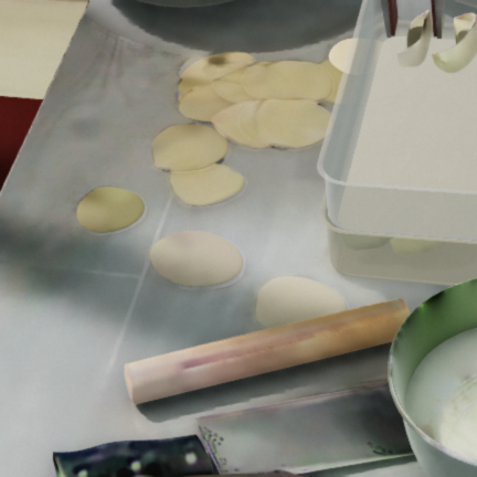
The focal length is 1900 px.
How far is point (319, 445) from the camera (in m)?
1.316
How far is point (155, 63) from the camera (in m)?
1.685
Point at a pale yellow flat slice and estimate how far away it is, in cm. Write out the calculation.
Location: (195, 191)
Opposite edges: (172, 190), (243, 179)
Size in pixels = sqrt((243 - 172)**2 + (190 - 179)**2) = 72 px
Real size ~ 5.9 cm
Depth = focal length * real size / size in pixels = 1900 * 5.9 / 72 = 155.7 cm
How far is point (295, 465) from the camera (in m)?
1.303
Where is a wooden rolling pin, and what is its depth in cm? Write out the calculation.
Location: (351, 337)
Opposite edges: (263, 330), (273, 370)
Size in pixels = sqrt((273 - 263)**2 + (370 - 330)**2) = 41 px
Real size ~ 3.0 cm
Depth = focal length * real size / size in pixels = 1900 * 3.0 / 41 = 139.0 cm
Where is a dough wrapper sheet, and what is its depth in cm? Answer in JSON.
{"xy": [276, 125], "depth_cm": 159.7}
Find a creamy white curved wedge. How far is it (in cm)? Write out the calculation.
Location: (415, 34)
Opposite edges: (406, 67), (430, 13)
Size in pixels = sqrt((430 - 406)**2 + (67 - 13)**2) = 59 px
Real size ~ 5.1 cm
Depth = focal length * real size / size in pixels = 1900 * 5.1 / 59 = 164.2 cm
